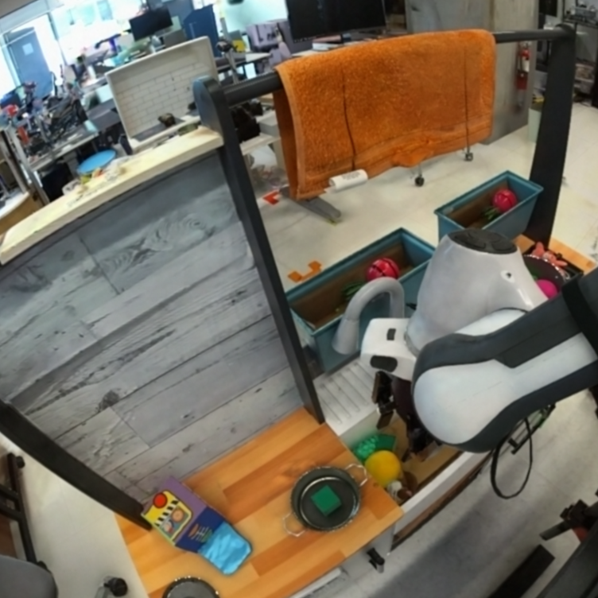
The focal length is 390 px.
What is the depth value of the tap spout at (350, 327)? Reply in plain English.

The tap spout at (350, 327) appears at a camera distance of 52.0 cm.

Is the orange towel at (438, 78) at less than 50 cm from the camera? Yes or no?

yes

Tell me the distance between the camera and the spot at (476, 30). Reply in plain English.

Looking through the camera, the spot at (476, 30) is about 38.8 cm away.

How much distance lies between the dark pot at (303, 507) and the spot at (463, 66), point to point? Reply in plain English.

distance from the dark pot at (303, 507) to the spot at (463, 66) is roughly 64.1 cm

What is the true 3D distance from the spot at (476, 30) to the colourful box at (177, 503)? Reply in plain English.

The real-world distance between the spot at (476, 30) and the colourful box at (177, 503) is approximately 75.2 cm.

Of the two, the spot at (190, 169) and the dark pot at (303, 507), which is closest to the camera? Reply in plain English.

Looking at the spot at (190, 169) and the dark pot at (303, 507), the camera sits closer to the spot at (190, 169).

